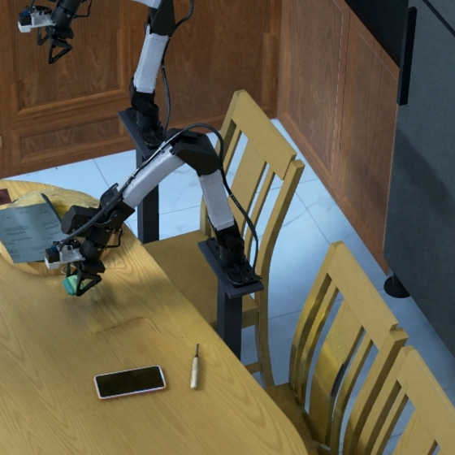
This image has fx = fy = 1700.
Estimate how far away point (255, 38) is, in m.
5.948
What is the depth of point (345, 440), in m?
4.247
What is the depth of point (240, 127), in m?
4.752
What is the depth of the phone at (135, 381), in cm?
400.7
